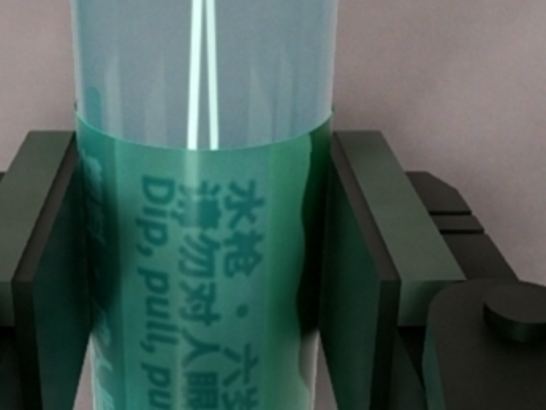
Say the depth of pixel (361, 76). 12 centimeters, roughly.
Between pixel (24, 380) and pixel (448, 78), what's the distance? ~7 centimeters
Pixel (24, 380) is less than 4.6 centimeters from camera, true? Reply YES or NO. NO
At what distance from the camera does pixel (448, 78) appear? About 11 centimeters from the camera.
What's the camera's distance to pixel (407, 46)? Roughly 11 centimeters from the viewpoint.
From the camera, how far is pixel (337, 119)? Its depth is about 12 centimeters.
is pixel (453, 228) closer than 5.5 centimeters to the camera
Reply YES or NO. NO
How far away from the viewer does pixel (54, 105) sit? Approximately 12 centimeters.
